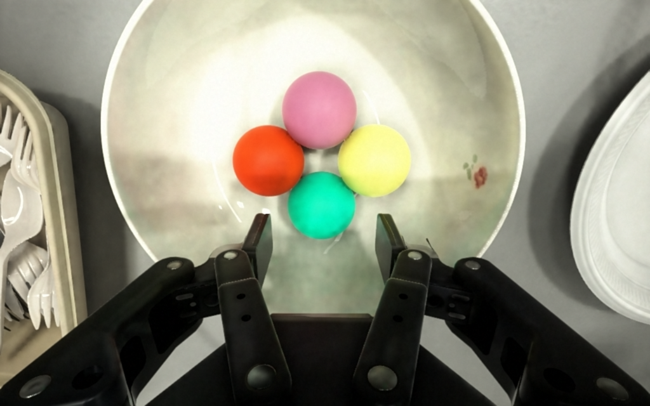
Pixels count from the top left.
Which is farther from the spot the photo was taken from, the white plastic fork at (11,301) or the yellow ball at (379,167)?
the white plastic fork

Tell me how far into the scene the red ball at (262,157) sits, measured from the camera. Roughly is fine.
16 cm

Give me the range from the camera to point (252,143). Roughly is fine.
16 cm

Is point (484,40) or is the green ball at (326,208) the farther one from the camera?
the green ball at (326,208)

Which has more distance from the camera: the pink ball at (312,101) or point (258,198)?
point (258,198)

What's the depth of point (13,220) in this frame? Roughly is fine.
22 cm

